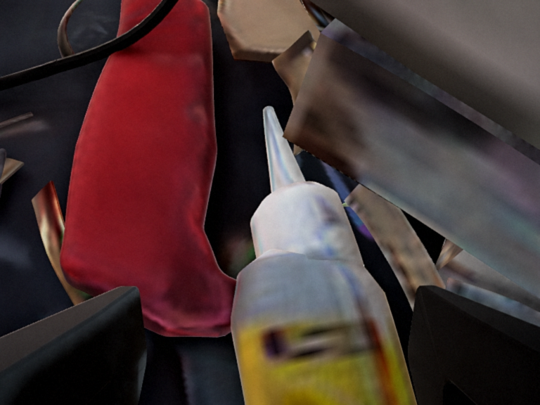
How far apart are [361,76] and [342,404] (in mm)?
56

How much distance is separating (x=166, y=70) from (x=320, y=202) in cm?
6.0

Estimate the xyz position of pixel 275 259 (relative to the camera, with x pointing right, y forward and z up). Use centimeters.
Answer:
(0.1, 9.7, -1.2)

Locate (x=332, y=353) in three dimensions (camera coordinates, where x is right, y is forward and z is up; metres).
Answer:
(0.012, 0.086, -0.028)

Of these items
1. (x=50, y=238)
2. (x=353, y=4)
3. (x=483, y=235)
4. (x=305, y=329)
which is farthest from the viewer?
(x=50, y=238)

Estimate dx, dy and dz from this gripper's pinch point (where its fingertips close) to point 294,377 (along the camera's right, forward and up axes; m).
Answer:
(0.003, 0.010, -0.013)

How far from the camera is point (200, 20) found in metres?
0.14

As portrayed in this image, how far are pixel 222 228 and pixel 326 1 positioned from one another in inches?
4.05

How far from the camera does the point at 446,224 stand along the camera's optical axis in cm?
7.0

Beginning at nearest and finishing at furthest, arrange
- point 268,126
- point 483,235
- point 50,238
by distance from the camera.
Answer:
point 483,235 → point 50,238 → point 268,126

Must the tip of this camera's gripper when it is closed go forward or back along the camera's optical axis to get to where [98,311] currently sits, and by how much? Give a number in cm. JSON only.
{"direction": "back", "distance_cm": 1.9}

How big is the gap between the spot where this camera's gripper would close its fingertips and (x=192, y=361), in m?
0.04

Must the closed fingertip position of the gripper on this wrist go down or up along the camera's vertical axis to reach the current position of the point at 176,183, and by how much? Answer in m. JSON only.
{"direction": "up", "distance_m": 0.023}

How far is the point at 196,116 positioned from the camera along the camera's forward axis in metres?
0.12

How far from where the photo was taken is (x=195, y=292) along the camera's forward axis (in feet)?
0.32

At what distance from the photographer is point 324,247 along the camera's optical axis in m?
0.10

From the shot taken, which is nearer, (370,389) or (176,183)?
(370,389)

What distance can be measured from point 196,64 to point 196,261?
62mm

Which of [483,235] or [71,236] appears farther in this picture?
[71,236]

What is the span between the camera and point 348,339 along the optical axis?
3.45 inches

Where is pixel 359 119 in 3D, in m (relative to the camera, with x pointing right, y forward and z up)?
(0.013, 0.065, 0.012)

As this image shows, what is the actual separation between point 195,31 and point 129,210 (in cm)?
6.5

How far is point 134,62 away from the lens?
0.427 ft

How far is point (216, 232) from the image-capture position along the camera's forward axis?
0.12 meters

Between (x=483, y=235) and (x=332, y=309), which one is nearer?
(x=483, y=235)

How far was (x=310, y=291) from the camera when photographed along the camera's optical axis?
92 mm

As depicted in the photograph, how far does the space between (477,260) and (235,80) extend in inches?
3.93
